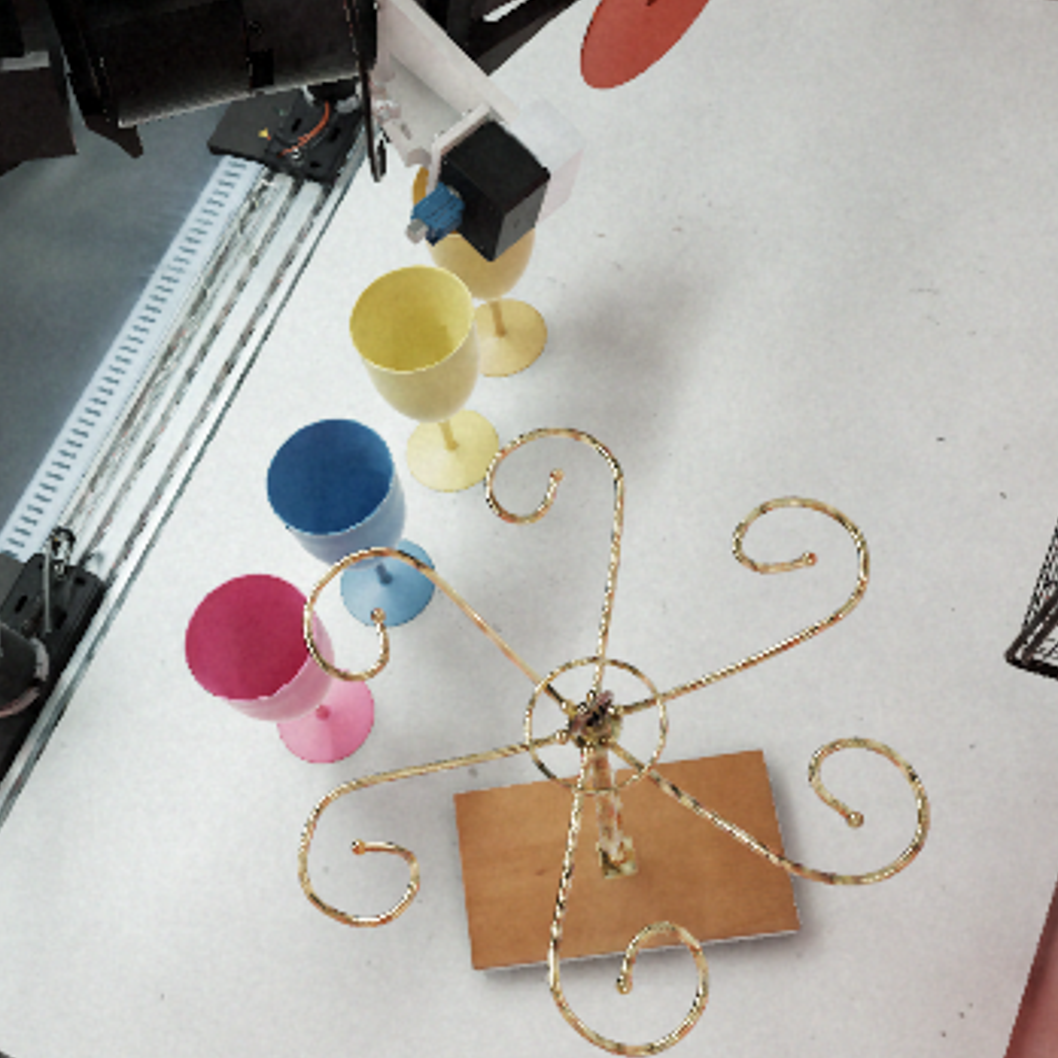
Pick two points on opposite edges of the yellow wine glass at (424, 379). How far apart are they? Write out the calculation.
Actual size: about 7.0 cm
Edge pixels: (376, 389), (479, 369)
Size in the image = sqrt((479 - 376)^2 + (389 - 369)^2) = 105 px
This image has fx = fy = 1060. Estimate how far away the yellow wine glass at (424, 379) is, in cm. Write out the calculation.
Depth = focal length * actual size / size in the image = 1060 * 7.0 / 105 = 70.7 cm
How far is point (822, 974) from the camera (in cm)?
67.5
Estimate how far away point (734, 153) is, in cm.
88.4
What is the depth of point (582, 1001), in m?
0.693
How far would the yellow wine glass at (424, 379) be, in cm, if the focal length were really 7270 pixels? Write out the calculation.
Depth = focal length * actual size / size in the image = 7270 * 7.0 / 105 = 484.7 cm
